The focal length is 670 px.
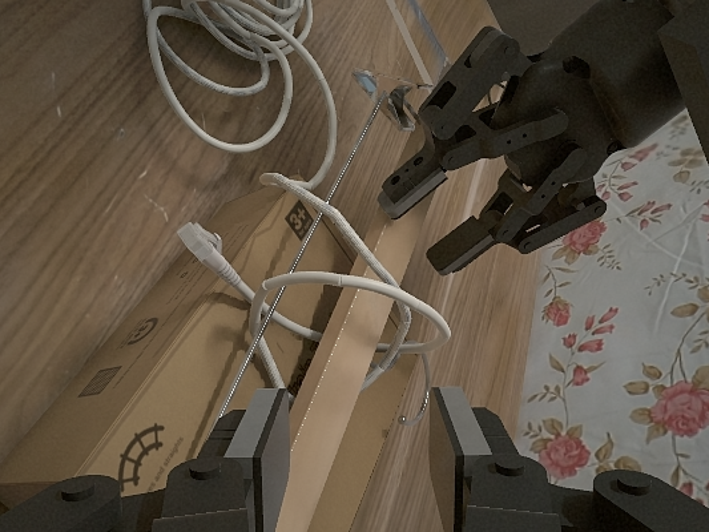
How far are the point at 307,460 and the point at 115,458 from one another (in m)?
0.09

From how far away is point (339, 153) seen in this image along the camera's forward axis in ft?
1.76

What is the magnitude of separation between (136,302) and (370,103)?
316 millimetres

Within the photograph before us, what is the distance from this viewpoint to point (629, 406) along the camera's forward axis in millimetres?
636

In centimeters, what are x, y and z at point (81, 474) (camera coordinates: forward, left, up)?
(24.1, 9.7, -7.4)

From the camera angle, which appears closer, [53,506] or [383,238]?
[53,506]

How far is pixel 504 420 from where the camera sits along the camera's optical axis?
670mm

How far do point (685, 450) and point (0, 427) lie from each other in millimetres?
535

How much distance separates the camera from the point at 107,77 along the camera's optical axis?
0.37m

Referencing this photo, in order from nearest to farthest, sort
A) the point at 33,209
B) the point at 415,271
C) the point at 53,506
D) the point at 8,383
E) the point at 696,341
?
1. the point at 53,506
2. the point at 8,383
3. the point at 33,209
4. the point at 415,271
5. the point at 696,341

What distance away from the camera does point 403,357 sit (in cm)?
42.2

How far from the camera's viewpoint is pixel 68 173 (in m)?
0.34

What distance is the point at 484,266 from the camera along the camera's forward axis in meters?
0.71

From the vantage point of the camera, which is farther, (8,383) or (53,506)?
(8,383)

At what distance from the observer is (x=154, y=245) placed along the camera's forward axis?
14.62 inches

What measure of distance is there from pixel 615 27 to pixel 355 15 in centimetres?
32.3

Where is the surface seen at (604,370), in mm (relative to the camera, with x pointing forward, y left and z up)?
(679, -257, -107)
